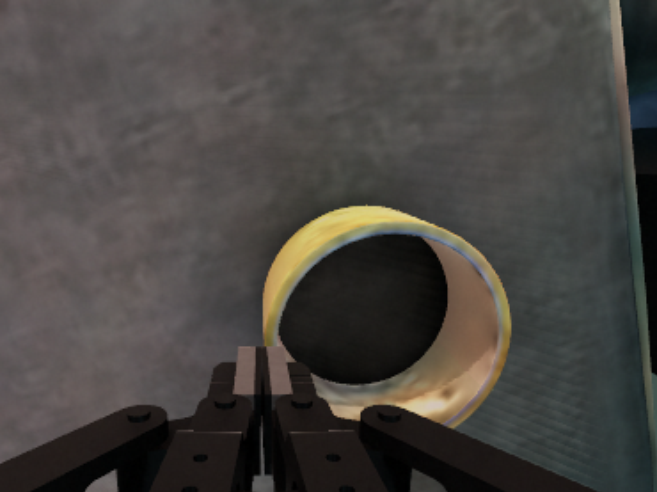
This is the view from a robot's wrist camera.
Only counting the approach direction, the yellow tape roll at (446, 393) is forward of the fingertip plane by 4cm.
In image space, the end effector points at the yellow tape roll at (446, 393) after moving down.
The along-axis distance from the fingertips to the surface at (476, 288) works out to 4cm.
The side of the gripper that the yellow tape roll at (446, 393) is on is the right.
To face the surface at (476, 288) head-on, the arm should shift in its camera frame up.
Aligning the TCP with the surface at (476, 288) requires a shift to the right.
